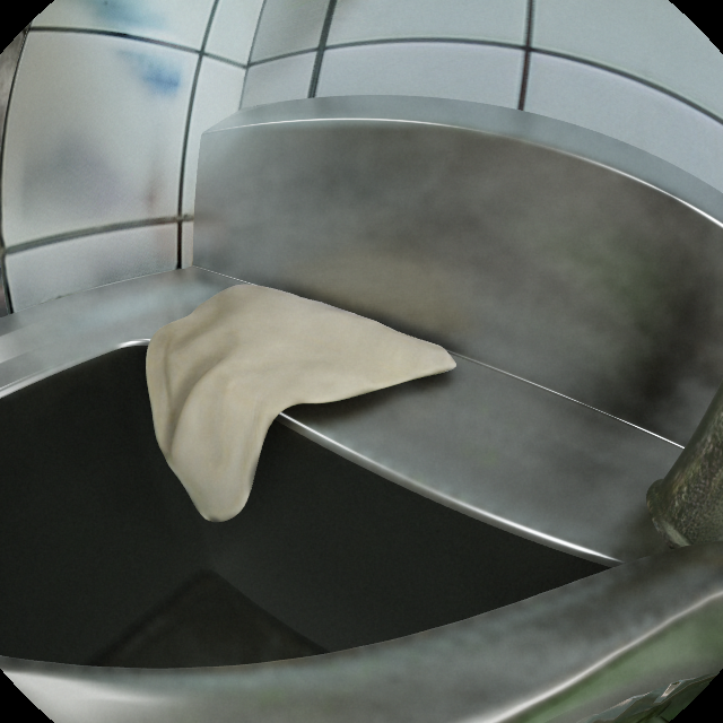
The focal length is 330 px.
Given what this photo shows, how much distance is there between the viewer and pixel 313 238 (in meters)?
0.17

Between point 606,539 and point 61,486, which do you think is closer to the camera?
point 606,539

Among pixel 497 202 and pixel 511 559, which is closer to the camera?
pixel 511 559

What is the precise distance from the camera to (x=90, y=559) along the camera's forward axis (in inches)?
4.72

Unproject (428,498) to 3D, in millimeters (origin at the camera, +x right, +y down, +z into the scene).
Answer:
(18, 38, 83)

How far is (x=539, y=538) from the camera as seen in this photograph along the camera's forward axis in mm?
70

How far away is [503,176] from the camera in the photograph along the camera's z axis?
111mm

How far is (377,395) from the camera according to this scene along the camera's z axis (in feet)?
0.39

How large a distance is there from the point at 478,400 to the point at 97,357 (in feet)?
0.54

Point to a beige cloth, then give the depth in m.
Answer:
[254, 362], 0.112 m

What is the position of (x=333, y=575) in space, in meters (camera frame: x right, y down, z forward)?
(-0.012, 0.095, 0.124)

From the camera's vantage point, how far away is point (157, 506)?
16.7 centimetres

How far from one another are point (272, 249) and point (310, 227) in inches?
1.21

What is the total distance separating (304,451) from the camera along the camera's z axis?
0.10 meters

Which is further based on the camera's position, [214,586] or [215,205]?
[214,586]

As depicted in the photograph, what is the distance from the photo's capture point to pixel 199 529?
192mm

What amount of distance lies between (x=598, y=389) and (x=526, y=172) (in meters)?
0.10

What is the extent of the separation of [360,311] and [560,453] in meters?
0.12
